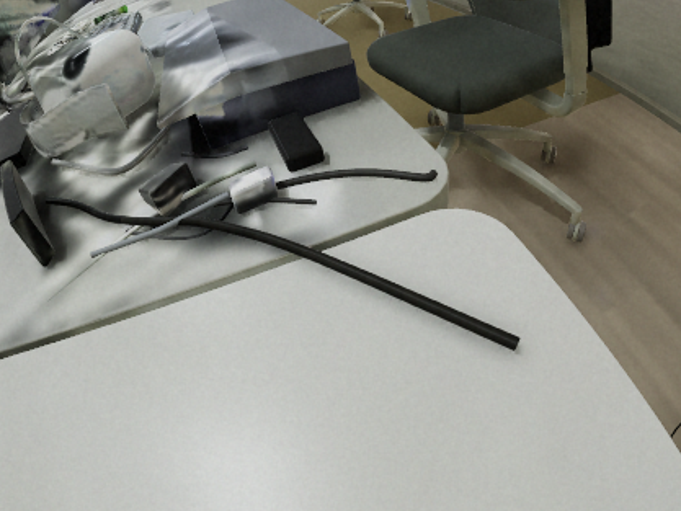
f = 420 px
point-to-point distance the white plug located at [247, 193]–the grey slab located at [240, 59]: 112 millimetres.
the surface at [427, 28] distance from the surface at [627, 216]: 844 millimetres.
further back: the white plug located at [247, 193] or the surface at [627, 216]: The surface at [627, 216].
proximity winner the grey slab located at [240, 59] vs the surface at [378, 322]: The surface at [378, 322].
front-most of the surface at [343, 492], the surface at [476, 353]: The surface at [343, 492].
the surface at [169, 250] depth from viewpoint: 233 millimetres.
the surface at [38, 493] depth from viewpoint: 137 millimetres.
